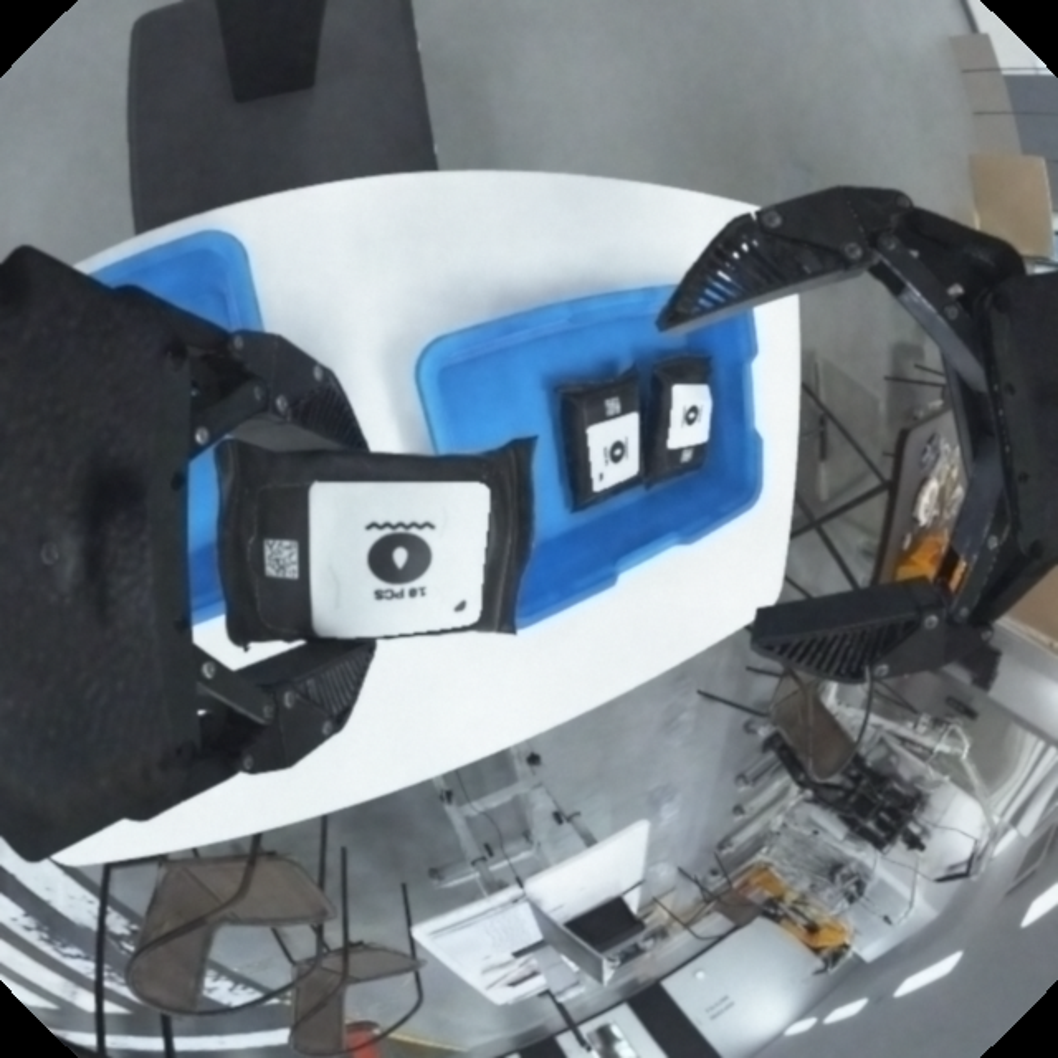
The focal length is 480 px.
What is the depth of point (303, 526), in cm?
15.3
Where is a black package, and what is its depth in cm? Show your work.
Location: (438, 554)
Edges: (376, 451), (378, 639)
Span in pixels = √((378 − 376)² + (639 − 451)²) = 188 px
Real span ≈ 6.7 cm
Depth = focal length × real span / span in pixels = 480 × 6.7 / 188 = 17.1 cm
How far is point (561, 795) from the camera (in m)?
1.116
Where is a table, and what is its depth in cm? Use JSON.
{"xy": [592, 870], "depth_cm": 91.2}
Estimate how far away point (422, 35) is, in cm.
72.1
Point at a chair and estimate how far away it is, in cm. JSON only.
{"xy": [230, 886], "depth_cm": 84.3}
